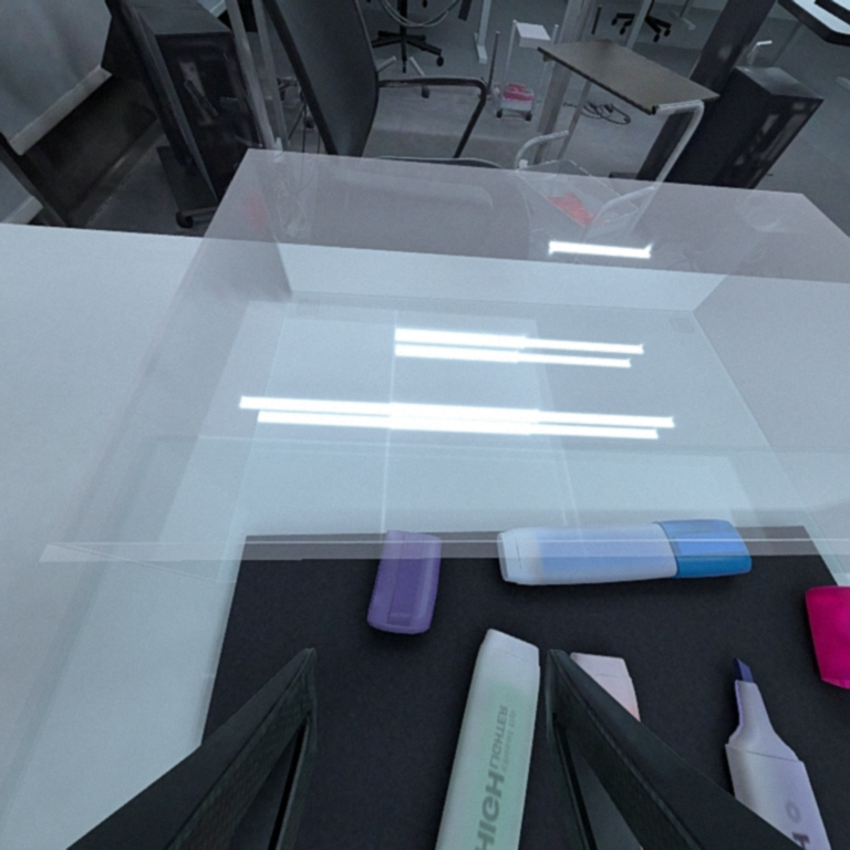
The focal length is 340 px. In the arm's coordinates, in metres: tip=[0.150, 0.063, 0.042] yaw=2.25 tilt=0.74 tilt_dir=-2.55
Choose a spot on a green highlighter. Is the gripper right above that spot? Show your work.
Green highlighter: at (494, 746)
Where the gripper would land: (415, 654)
Gap right in the image ~ 0.027 m
Gap up in the image ~ -0.026 m
Image right, in the arm's axes = (cos(yaw), sin(yaw)) = (cos(2.25), sin(2.25)) = (-0.628, 0.778)
Image up, in the arm's axes = (-sin(yaw), cos(yaw)) = (-0.778, -0.628)
Move = gap right * image right + gap up * image up = 0.027 * (-0.628, 0.778) + (-0.026) * (-0.778, -0.628) = (0.003, 0.037) m
Target = tip + move = (0.150, 0.063) + (0.003, 0.037) = (0.153, 0.100) m
Length of the move = sqrt(0.003**2 + 0.037**2) = 0.037 m
Lined up (within 0.02 m)? 0.037 >= 0.02, so no
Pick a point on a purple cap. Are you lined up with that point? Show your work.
Purple cap: at (407, 613)
Where the gripper would land: (415, 654)
Gap right in the image ~ -0.004 m
Gap up in the image ~ 0.015 m
Image right, in the arm's axes = (cos(yaw), sin(yaw)) = (cos(2.25), sin(2.25)) = (-0.628, 0.778)
Image up, in the arm's axes = (-sin(yaw), cos(yaw)) = (-0.778, -0.628)
Move = gap right * image right + gap up * image up = -0.004 * (-0.628, 0.778) + 0.015 * (-0.778, -0.628) = (-0.009, -0.013) m
Target = tip + move = (0.150, 0.063) + (-0.009, -0.013) = (0.141, 0.050) m
Length of the move = sqrt((-0.009)**2 + (-0.013)**2) = 0.016 m
Lined up (within 0.02 m)? 0.016 < 0.02, so yes
